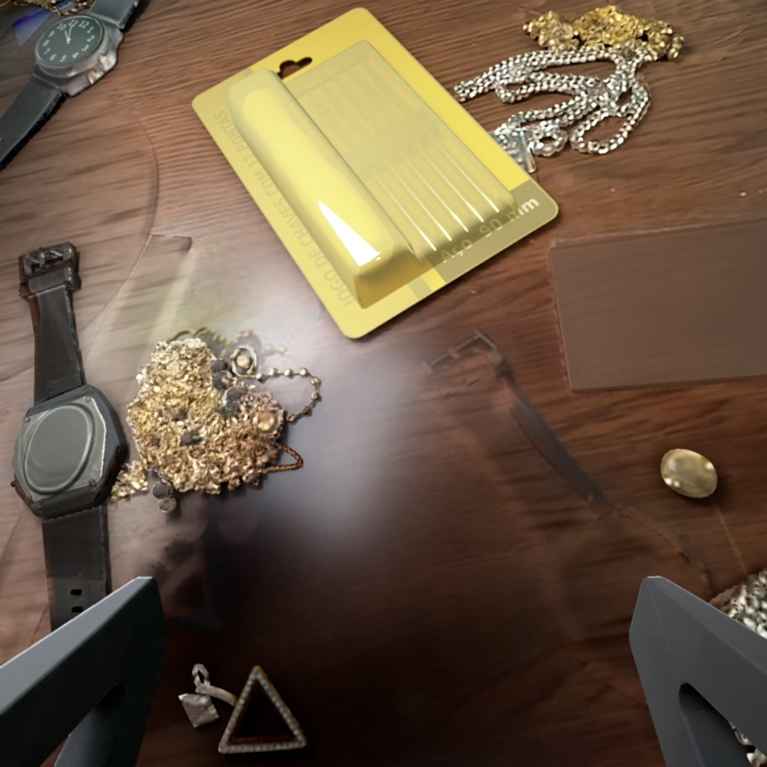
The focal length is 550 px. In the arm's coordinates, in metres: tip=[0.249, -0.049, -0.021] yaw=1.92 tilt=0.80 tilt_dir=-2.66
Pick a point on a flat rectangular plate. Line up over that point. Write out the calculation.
Flat rectangular plate: at (665, 317)
Spot straight below the gripper: (425, 601)
Gap right in the image ≈ 0.077 m
Gap up in the image ≈ 0.082 m
Image right, in the arm's axes = (cos(yaw), sin(yaw)) = (cos(1.92), sin(1.92)) = (-0.342, 0.940)
Image up, in the arm's axes = (-sin(yaw), cos(yaw)) = (-0.940, -0.342)
Move = gap right × image right + gap up × image up = 0.077 × (-0.342, 0.940) + 0.082 × (-0.940, -0.342) = (-0.103, 0.044) m
Target = tip + move = (0.249, -0.049) + (-0.103, 0.044) = (0.146, -0.005) m
Distance to move = √((-0.103)² + 0.044²) = 0.112 m
Lined up already (within 0.02 m)? 0.112 ≥ 0.02, so no
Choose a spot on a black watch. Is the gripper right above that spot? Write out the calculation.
Black watch: at (74, 446)
Spot straight below the gripper: (425, 601)
Gap right in the image ≈ -0.110 m
Gap up in the image ≈ 0.045 m
Image right, in the arm's axes = (cos(yaw), sin(yaw)) = (cos(1.92), sin(1.92)) = (-0.342, 0.940)
Image up, in the arm's axes = (-sin(yaw), cos(yaw)) = (-0.940, -0.342)
Move = gap right × image right + gap up × image up = -0.110 × (-0.342, 0.940) + 0.045 × (-0.940, -0.342) = (-0.005, -0.119) m
Target = tip + move = (0.249, -0.049) + (-0.005, -0.119) = (0.244, -0.168) m
Distance to move = √((-0.005)² + (-0.119)²) = 0.119 m
Lined up (within 0.02 m)? 0.119 ≥ 0.02, so no
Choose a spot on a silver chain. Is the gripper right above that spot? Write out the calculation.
Silver chain: at (512, 143)
Spot straight below the gripper: (425, 601)
Gap right in the image ≈ 0.036 m
Gap up in the image ≈ 0.157 m
Image right, in the arm's axes = (cos(yaw), sin(yaw)) = (cos(1.92), sin(1.92)) = (-0.342, 0.940)
Image up, in the arm's axes = (-sin(yaw), cos(yaw)) = (-0.940, -0.342)
Move = gap right × image right + gap up × image up = 0.036 × (-0.342, 0.940) + 0.157 × (-0.940, -0.342) = (-0.160, -0.020) m
Target = tip + move = (0.249, -0.049) + (-0.160, -0.020) = (0.089, -0.069) m
Distance to move = √((-0.160)² + (-0.020)²) = 0.161 m
Lined up (within 0.02 m)? 0.161 ≥ 0.02, so no
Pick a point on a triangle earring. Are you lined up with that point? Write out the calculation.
Triangle earring: at (203, 713)
Spot straight below the gripper: (425, 601)
Gap right in the image ≈ -0.059 m
Gap up in the image ≈ -0.027 m
Image right, in the arm's axes = (cos(yaw), sin(yaw)) = (cos(1.92), sin(1.92)) = (-0.342, 0.940)
Image up, in the arm's axes = (-sin(yaw), cos(yaw)) = (-0.940, -0.342)
Move = gap right × image right + gap up × image up = -0.059 × (-0.342, 0.940) + (-0.027) × (-0.940, -0.342) = (0.046, -0.046) m
Target = tip + move = (0.249, -0.049) + (0.046, -0.046) = (0.295, -0.095) m
Distance to move = √(0.046² + (-0.046)²) = 0.065 m
Lined up (within 0.02 m)? 0.065 ≥ 0.02, so no
